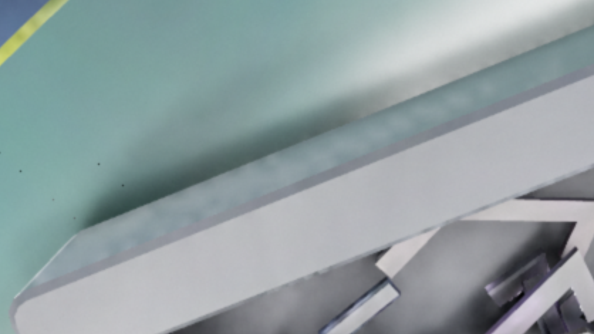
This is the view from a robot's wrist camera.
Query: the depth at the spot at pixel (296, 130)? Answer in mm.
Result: 168
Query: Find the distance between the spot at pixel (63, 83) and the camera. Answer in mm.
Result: 168
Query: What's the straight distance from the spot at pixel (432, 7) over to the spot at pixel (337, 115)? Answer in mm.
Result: 24
